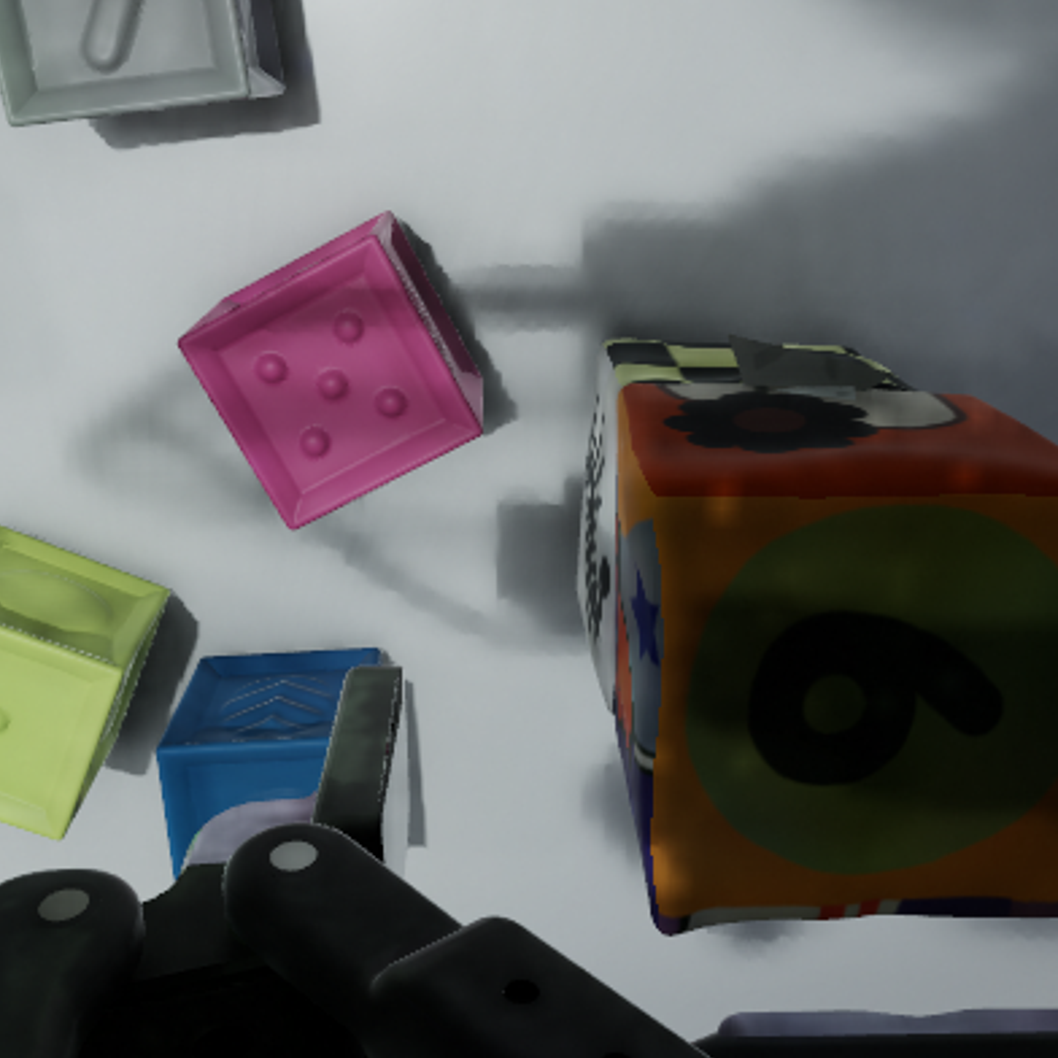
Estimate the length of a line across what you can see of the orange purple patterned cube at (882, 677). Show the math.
Actual size ~ 9.4 cm
Edges: (882, 392), (882, 914)
Size in pixels = 914 - 392 = 522 px
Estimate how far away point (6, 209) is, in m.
0.332
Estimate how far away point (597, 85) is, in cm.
32.4
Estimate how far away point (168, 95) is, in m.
0.273
